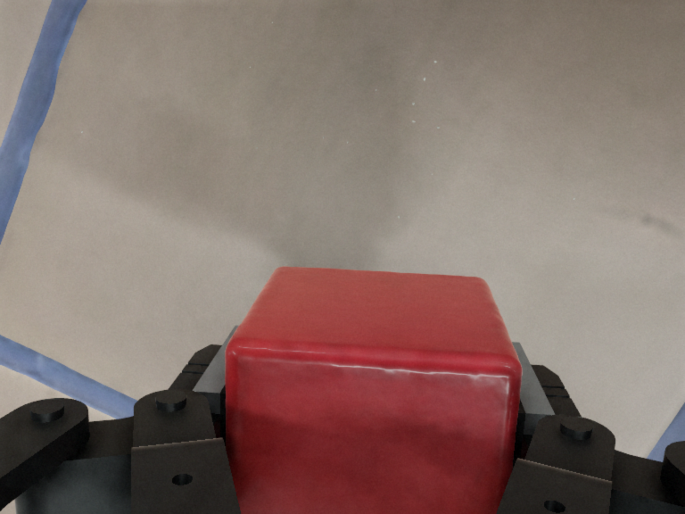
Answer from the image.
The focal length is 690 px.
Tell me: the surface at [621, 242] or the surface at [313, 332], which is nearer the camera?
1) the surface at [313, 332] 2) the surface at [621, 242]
1) the surface at [313, 332]
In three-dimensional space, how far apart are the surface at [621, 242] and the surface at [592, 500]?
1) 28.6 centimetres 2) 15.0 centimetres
2) 15.0 centimetres
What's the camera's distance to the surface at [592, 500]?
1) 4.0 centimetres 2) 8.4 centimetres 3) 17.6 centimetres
2) 8.4 centimetres
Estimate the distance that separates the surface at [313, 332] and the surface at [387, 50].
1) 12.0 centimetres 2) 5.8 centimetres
1) 12.0 centimetres
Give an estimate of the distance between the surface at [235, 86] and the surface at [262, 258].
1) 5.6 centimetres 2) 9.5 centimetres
1) 5.6 centimetres
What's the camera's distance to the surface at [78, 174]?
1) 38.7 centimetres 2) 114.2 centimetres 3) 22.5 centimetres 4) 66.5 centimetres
3) 22.5 centimetres
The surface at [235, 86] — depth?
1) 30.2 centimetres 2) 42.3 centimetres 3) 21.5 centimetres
3) 21.5 centimetres
